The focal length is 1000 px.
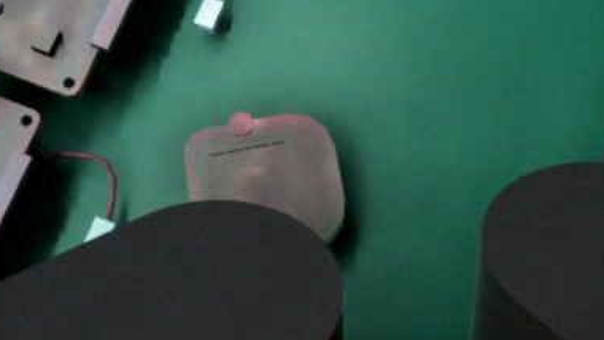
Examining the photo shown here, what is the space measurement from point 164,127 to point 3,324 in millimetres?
80

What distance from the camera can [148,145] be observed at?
0.166 metres

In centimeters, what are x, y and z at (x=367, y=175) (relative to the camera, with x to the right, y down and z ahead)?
(1.1, 0.1, 16.3)

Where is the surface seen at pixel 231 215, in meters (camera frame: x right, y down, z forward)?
(-0.007, 0.005, 0.100)

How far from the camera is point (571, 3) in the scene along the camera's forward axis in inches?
6.65

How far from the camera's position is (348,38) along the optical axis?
0.555 ft

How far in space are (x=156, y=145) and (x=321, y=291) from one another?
0.080m

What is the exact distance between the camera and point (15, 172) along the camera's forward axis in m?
0.148

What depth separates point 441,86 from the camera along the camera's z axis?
0.166m

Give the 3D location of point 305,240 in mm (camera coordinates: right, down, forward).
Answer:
(0, 7, 97)

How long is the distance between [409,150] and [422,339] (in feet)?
0.100

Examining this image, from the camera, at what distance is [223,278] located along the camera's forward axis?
0.307ft

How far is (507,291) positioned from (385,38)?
0.276ft

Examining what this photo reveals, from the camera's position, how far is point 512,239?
97mm

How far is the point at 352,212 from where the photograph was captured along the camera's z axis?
16.2 centimetres

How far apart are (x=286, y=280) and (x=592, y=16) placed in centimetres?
9.7

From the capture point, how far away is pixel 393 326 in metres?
0.157
